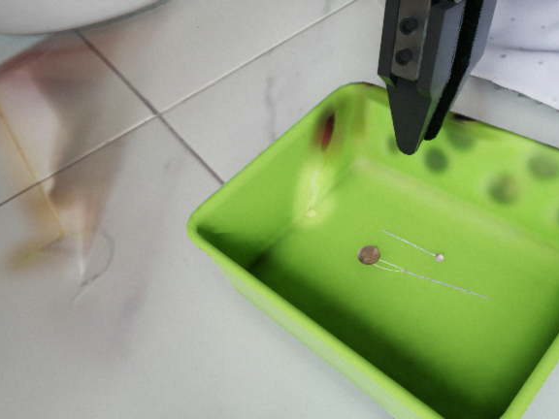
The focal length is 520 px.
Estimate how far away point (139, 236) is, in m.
0.306
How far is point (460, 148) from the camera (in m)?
0.242
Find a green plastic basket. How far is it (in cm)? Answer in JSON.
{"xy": [545, 254], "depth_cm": 23.5}
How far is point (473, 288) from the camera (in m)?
0.232
